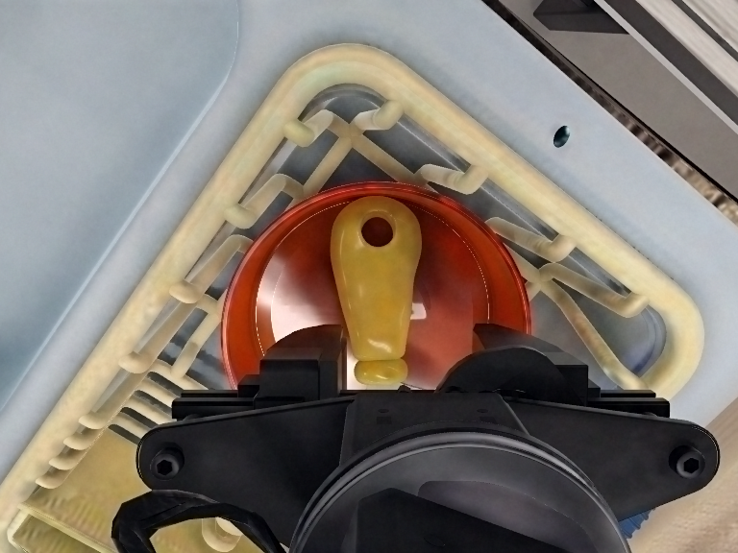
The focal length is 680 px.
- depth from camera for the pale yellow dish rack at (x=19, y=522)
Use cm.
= 19.8
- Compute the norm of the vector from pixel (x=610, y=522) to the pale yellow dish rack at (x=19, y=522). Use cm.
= 18.3
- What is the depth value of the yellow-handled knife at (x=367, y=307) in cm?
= 20.0
